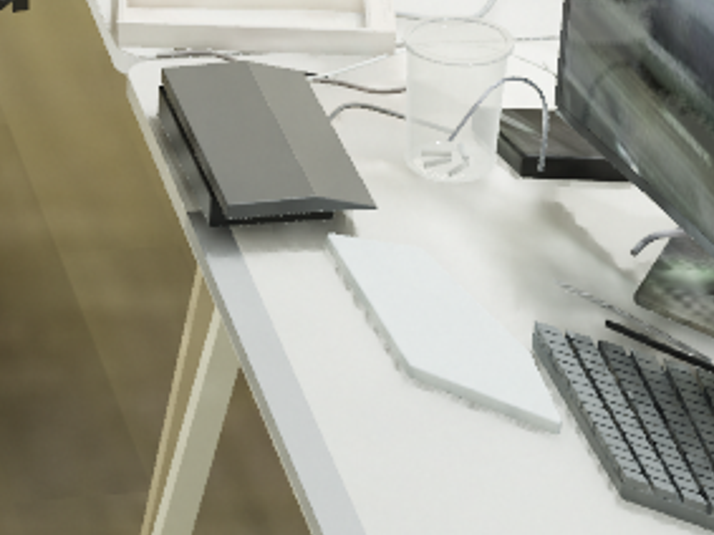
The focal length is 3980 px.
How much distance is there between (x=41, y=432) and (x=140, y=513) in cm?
21.8

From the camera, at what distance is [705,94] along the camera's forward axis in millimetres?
3570

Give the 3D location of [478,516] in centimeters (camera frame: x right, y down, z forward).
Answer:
(10.2, 21.0, 336.8)

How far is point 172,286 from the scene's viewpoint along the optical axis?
5.205 m

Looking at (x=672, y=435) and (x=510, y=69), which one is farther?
(x=510, y=69)

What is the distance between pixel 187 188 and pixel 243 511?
0.924 m

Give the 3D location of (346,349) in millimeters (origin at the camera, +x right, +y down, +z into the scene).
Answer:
(-9, 74, 3609)

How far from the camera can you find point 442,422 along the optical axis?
3503 mm

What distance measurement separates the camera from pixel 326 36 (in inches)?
163.50

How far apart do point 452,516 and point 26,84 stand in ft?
8.069

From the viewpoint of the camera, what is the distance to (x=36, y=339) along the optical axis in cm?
506.0

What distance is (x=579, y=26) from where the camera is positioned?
149.55 inches

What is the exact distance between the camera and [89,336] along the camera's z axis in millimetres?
5073

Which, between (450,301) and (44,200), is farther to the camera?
(44,200)

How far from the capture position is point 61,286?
518.7 centimetres

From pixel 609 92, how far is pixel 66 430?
1.309 m

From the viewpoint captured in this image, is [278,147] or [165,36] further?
[165,36]
